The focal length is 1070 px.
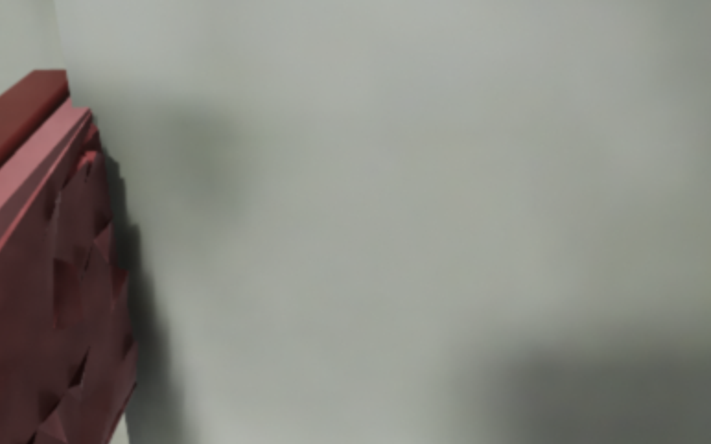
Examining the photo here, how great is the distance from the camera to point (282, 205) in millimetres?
71

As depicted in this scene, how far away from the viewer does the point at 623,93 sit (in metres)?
0.065

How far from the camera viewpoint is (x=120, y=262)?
7.4cm

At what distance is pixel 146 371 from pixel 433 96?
1.13 inches

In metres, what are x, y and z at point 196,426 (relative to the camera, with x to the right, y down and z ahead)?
(-0.011, 0.015, 0.079)

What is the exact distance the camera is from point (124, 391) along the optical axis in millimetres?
74

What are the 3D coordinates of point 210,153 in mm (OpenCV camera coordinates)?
(-9, -4, 70)

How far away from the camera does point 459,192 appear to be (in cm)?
6.9

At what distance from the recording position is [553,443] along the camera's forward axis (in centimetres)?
7.7

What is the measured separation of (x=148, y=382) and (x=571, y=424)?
0.099 ft

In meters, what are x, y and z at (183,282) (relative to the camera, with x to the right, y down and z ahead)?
(-0.012, 0.004, 0.074)

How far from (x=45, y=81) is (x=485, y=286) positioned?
0.032 meters

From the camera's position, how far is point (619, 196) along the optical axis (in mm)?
68

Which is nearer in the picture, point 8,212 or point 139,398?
point 8,212

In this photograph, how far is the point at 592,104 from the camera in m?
0.066

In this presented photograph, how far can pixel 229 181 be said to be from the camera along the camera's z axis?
7.0cm
